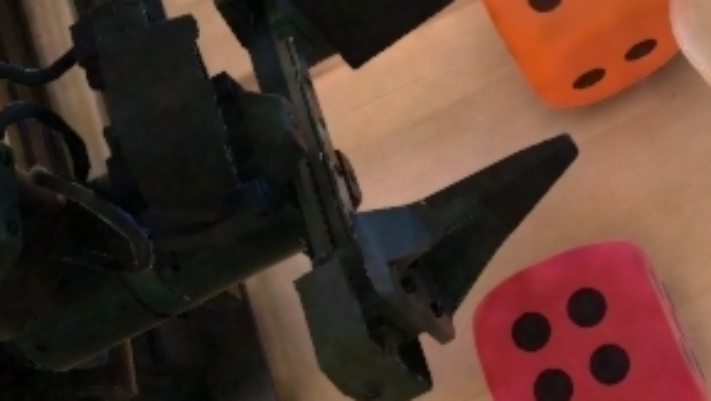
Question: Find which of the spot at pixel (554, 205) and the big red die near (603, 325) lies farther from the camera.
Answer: spot at pixel (554, 205)

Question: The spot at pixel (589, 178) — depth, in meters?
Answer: 0.665

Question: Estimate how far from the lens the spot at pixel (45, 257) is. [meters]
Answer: 0.455

